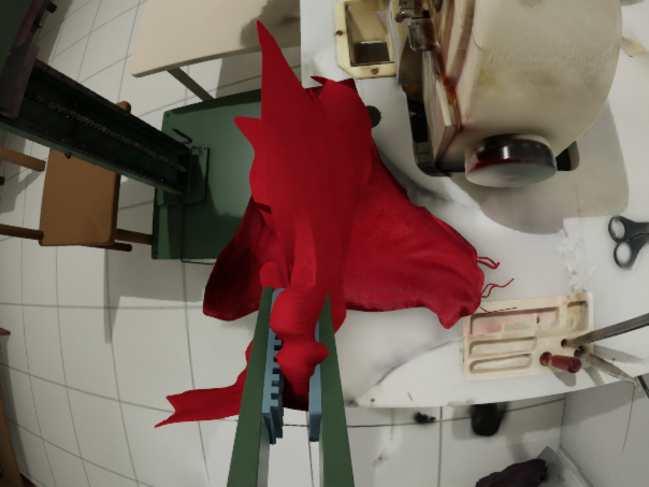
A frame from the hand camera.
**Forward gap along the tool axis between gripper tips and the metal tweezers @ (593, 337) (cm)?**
3.9 cm

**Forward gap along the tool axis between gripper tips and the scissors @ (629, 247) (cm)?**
10.3 cm

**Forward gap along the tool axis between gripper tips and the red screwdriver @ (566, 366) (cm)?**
2.3 cm

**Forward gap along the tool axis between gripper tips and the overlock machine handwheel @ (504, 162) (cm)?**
12.2 cm

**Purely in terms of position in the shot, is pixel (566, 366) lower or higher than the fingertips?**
lower

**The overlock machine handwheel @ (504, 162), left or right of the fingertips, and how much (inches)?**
right by 5.8 in

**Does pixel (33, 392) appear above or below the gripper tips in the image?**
below

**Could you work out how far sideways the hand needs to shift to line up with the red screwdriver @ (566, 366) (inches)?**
right by 8.4 in

